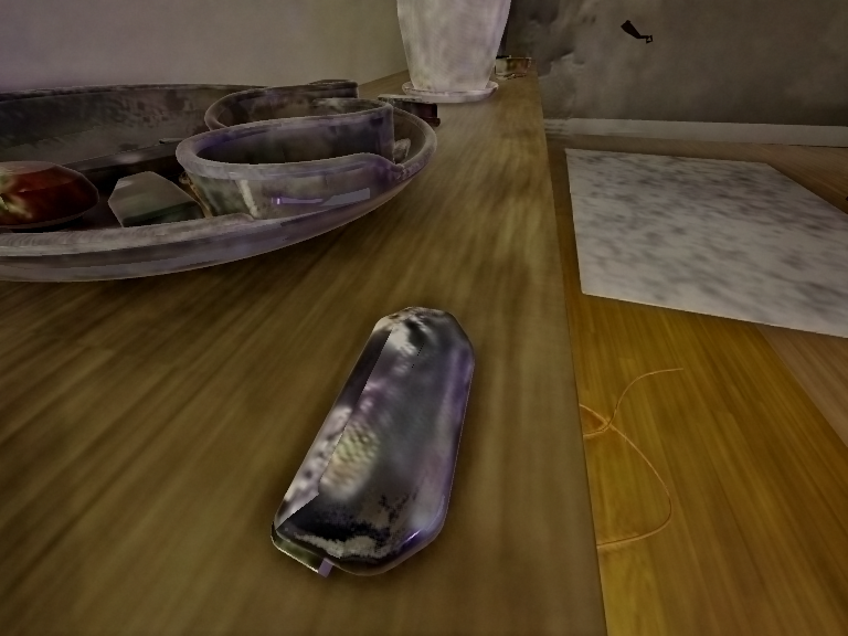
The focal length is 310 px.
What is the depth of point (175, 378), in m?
0.100
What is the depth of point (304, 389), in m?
0.097
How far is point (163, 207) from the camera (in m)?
0.134
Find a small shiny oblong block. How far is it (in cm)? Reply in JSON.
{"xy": [351, 488], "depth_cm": 6.1}
